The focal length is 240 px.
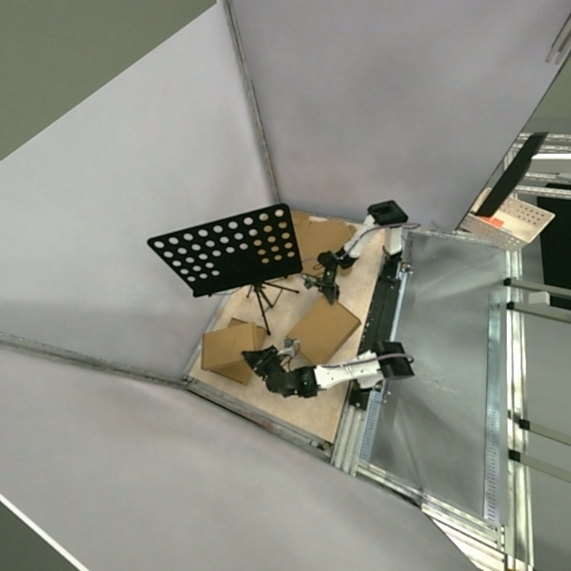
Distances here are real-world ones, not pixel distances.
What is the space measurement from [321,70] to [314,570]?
1312 mm

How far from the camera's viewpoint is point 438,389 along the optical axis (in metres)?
0.94

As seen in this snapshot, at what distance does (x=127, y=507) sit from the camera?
23.8cm

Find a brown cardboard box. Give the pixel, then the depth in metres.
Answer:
(326, 341), 0.955 metres

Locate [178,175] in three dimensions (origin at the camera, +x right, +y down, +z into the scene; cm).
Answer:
(-37.8, -38.9, 84.4)

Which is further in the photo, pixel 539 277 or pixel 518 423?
pixel 539 277

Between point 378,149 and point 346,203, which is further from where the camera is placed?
point 346,203

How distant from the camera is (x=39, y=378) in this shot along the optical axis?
0.44 metres

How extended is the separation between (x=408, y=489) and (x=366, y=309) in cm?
67.5

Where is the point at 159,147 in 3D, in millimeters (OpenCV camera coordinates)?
(-398, -435, 751)

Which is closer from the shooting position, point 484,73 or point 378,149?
point 484,73

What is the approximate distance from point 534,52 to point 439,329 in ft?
3.10

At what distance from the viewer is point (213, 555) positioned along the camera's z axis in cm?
23.0

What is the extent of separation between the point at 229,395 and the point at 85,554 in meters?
0.99

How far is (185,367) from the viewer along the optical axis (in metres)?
1.15

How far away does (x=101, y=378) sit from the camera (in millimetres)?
656

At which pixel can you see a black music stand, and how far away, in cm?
[235, 267], 78.0 cm

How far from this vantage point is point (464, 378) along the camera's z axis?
3.102 feet

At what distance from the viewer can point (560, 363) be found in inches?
61.10
